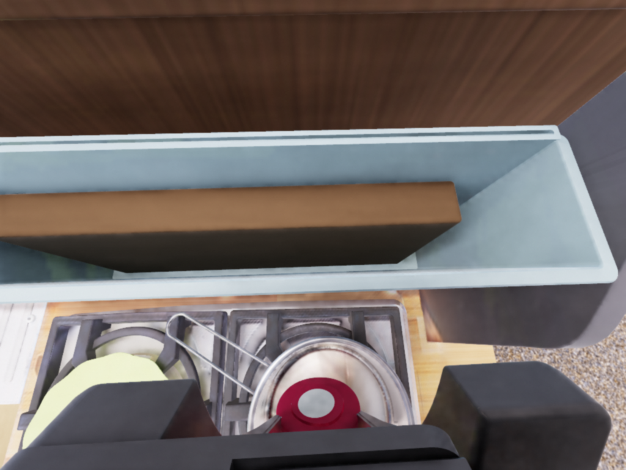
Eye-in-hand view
1. Quick check: how far is the brown rectangular block near (285, 230) from point (444, 171)?
7.2 cm.
2. Guess how far the brown rectangular block near (285, 230) is from the lens.
11.6 cm.
3. From this vantage point, how far off is point (112, 56)?
21.2 cm.
